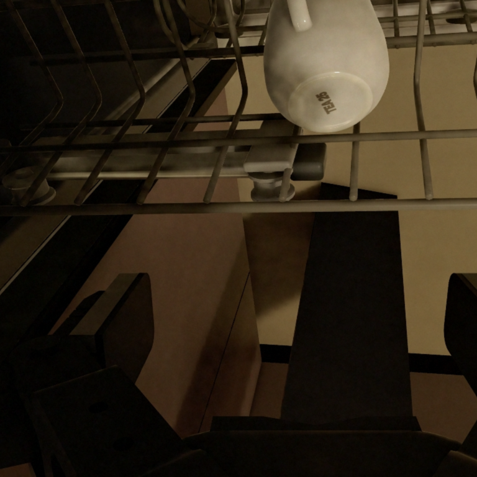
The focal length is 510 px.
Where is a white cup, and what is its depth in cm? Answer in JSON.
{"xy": [310, 39], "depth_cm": 24.3}
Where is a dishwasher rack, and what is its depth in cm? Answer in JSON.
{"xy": [274, 192], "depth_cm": 27.6}
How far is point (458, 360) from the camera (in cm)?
13.0
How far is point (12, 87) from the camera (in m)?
0.572
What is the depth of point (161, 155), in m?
0.290
